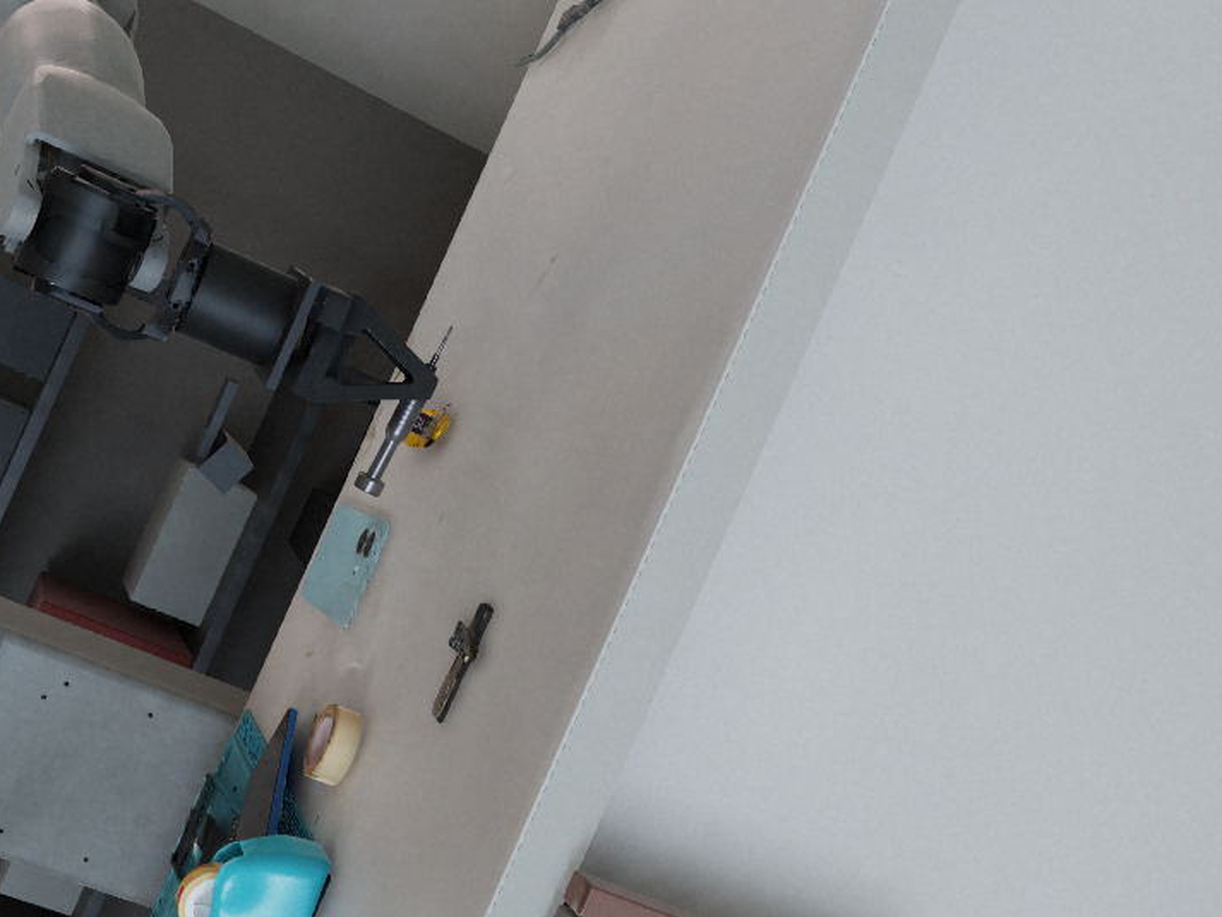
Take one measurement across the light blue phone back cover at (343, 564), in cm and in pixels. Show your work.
Real span ≈ 8.0 cm
Edges: (322, 613), (366, 512)
Span in pixels = √((366 - 322)² + (613 - 512)²) = 110 px
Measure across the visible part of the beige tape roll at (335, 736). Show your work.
Real span ≈ 4.6 cm
Edges: (319, 781), (346, 709)
Span in pixels = √((346 - 319)² + (781 - 709)²) = 77 px
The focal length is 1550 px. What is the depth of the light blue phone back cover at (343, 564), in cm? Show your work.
Depth = focal length · real span / span in pixels = 1550 · 8.0 / 110 = 112.7 cm
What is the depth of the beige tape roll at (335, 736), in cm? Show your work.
Depth = focal length · real span / span in pixels = 1550 · 4.6 / 77 = 92.6 cm
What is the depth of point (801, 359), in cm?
69.0
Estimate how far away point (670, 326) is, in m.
0.757
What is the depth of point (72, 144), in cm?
89.6
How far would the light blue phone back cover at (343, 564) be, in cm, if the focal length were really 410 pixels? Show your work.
Depth = focal length · real span / span in pixels = 410 · 8.0 / 110 = 29.8 cm
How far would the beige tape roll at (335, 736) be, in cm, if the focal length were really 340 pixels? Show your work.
Depth = focal length · real span / span in pixels = 340 · 4.6 / 77 = 20.3 cm
